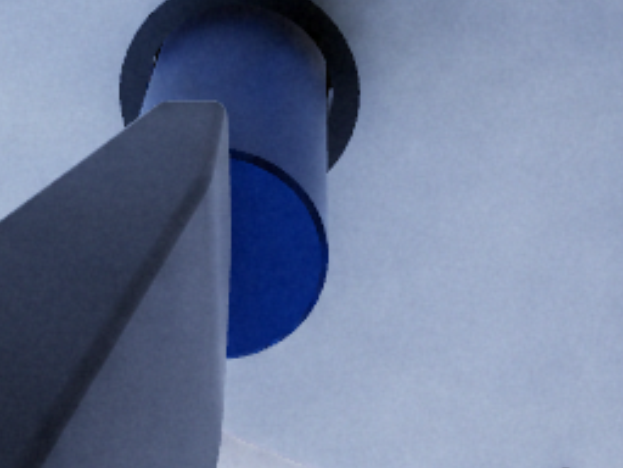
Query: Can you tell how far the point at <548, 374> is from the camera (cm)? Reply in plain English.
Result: I'd say 17.1 centimetres.
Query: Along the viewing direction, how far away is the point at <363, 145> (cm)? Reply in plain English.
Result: 16.3 centimetres, roughly.
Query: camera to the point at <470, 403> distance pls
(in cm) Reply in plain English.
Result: Roughly 17.2 centimetres from the viewpoint.
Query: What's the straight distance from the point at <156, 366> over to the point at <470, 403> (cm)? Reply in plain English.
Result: ~9.4 centimetres
